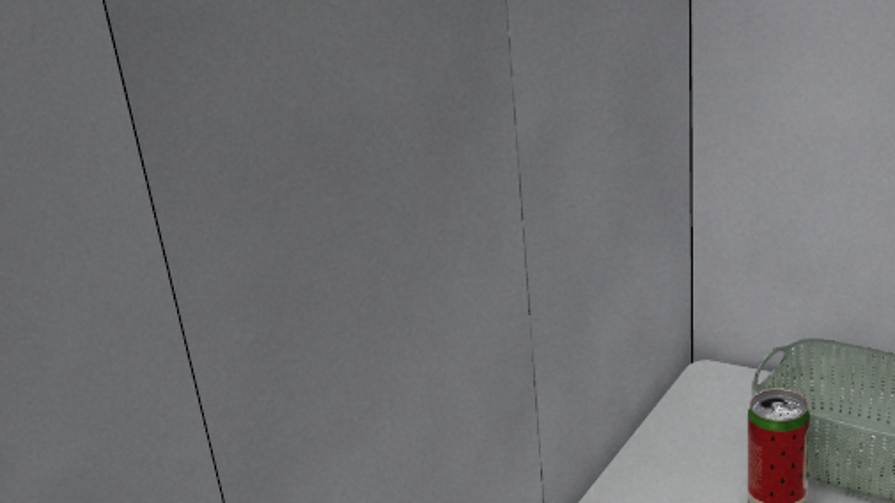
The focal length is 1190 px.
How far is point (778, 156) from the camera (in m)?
1.327
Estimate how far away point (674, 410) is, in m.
1.400
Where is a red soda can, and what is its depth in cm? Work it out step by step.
Location: (768, 491)
Edge pixels: (748, 465), (808, 466)
Apparent span = √((808 − 748)² + (466 − 465)²) = 60 px
True span ≈ 5.5 cm
Depth = focal length × true span / apparent span = 1190 × 5.5 / 60 = 109.1 cm
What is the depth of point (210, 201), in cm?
71.4
